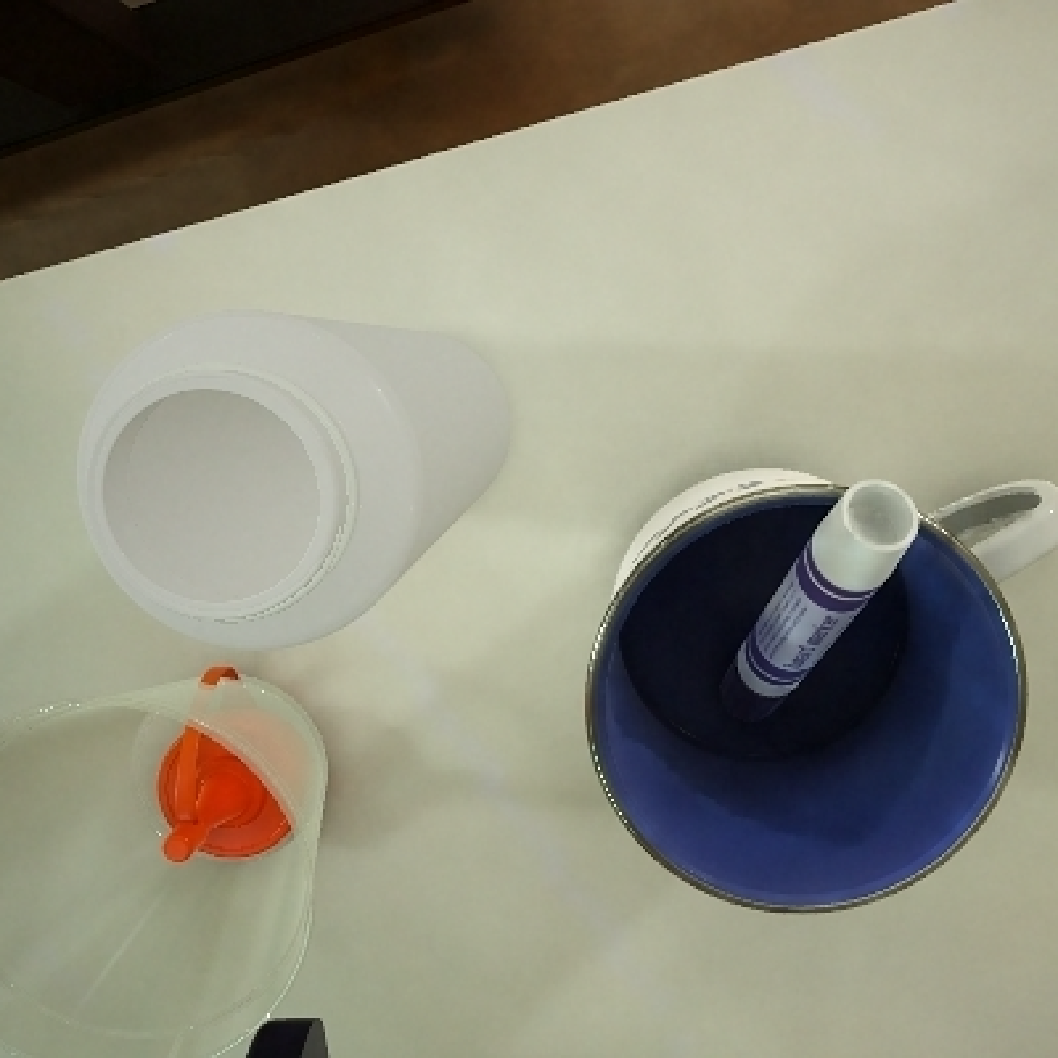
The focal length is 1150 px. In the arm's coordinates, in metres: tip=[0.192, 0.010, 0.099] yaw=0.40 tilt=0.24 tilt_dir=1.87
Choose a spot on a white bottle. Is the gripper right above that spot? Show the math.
White bottle: pixel (371, 453)
Spot straight below the gripper: (658, 625)
Offset right in the image ≈ -0.048 m
Offset up in the image ≈ 0.064 m
Image right, in the arm's axes = (cos(yaw), sin(yaw)) = (cos(0.40), sin(0.40)) = (0.921, 0.389)
Image up, in the arm's axes = (-sin(yaw), cos(yaw)) = (-0.389, 0.921)
Move = offset right × image right + offset up × image up = -0.048 × (0.921, 0.389) + 0.064 × (-0.389, 0.921) = (-0.069, 0.040) m
Target = tip + move = (0.192, 0.010) + (-0.069, 0.040) = (0.123, 0.050) m
Length of the move = √((-0.069)² + 0.040²) = 0.080 m
Lined up (within 0.02 m)? 0.080 ≥ 0.02, so no
